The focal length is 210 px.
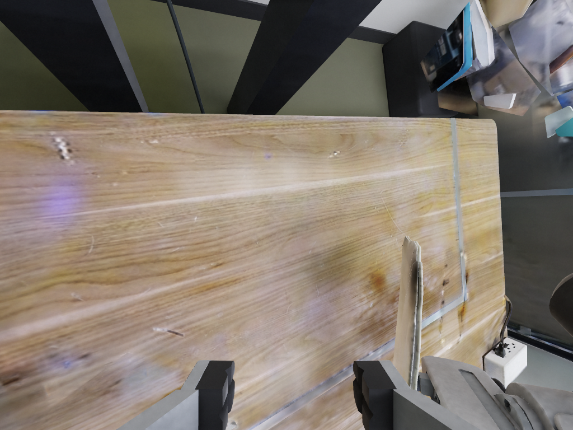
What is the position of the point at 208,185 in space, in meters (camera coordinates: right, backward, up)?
(-0.106, -0.290, 0.040)

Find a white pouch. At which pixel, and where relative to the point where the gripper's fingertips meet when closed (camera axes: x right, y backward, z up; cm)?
(413, 303), offset (12.6, -12.7, -2.2)

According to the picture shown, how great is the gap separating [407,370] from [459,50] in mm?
1500

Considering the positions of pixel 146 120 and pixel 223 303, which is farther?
pixel 223 303

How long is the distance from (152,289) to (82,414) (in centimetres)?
14.8

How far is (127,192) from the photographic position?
0.25m

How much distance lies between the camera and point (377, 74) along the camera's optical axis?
1584 millimetres

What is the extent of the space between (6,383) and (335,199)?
448 millimetres

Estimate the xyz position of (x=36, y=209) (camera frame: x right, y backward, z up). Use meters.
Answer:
(-0.257, -0.221, 0.005)

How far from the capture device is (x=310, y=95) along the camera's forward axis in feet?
4.42

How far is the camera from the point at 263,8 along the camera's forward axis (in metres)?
1.12

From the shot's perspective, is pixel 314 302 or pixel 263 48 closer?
pixel 314 302

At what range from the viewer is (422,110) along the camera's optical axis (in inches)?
56.33

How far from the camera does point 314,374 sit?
0.37 metres

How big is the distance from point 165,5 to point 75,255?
4.354ft

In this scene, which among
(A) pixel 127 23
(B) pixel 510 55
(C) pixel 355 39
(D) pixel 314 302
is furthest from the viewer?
(C) pixel 355 39

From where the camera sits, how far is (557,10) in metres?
0.99

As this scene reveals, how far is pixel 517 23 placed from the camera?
1.11 meters
